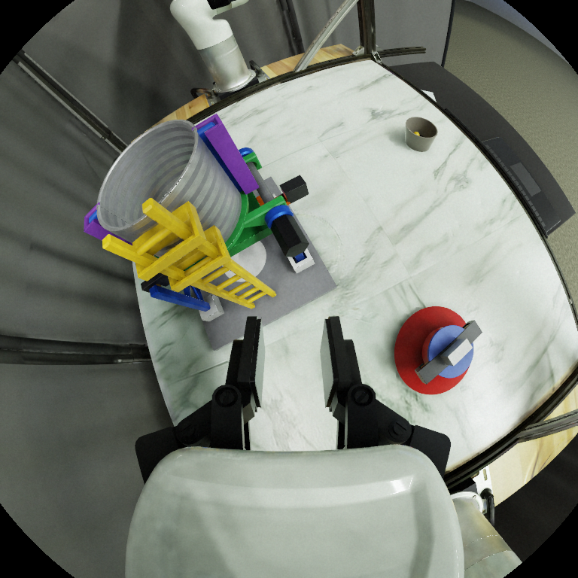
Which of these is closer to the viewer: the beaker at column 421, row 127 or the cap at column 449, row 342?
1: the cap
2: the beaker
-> 1
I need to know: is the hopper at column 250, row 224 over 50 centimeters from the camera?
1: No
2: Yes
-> 1
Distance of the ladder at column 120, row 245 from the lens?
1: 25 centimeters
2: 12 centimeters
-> 2
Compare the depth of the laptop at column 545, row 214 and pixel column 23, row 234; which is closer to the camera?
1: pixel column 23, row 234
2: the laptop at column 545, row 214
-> 1
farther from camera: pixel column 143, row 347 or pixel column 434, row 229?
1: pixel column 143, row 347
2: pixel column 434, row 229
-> 1
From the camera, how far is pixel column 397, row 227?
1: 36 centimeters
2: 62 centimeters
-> 1
